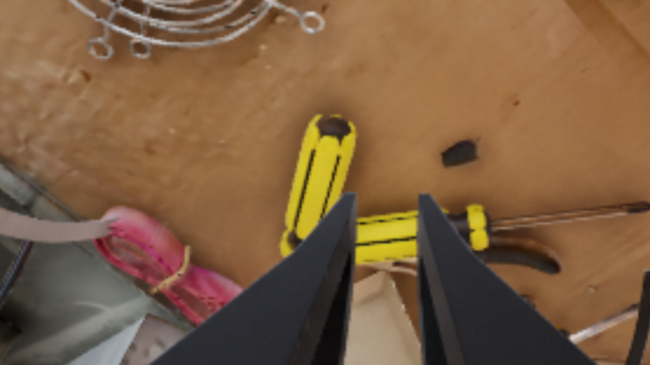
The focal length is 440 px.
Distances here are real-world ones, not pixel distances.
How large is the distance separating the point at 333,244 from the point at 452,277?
24 mm

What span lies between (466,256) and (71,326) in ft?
0.897

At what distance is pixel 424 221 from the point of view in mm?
95

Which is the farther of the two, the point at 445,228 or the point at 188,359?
the point at 445,228

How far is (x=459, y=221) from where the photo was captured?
192mm

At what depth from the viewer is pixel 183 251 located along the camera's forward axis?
0.793 feet

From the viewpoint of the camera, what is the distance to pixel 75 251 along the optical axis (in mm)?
254

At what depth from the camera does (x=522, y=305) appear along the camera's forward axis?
6.4 cm

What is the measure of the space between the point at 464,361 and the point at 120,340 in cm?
23.7

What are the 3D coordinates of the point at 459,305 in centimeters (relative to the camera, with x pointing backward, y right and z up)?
(-6.5, 2.1, -1.7)

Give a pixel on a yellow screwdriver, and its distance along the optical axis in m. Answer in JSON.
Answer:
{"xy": [478, 221], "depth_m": 0.187}

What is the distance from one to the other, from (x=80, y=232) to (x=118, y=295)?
0.071 metres

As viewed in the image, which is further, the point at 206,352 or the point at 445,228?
the point at 445,228

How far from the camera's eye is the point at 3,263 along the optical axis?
0.266 metres

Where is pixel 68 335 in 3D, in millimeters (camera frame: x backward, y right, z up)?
(-301, -132, -80)

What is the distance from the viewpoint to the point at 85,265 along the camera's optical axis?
10.22 inches

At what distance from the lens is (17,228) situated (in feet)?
0.633
